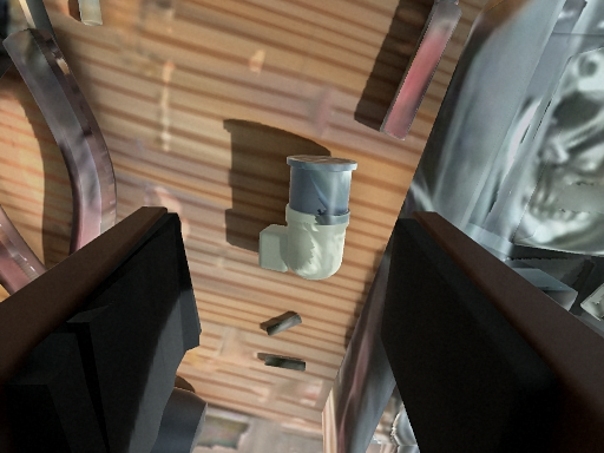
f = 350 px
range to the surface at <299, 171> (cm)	11.4
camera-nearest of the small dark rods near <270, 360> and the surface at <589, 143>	surface at <589, 143>
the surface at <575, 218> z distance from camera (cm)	11.4
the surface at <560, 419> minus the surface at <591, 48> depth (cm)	-9.3
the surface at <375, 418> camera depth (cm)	10.3
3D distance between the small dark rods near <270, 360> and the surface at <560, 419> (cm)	13.6
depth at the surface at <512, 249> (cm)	13.9
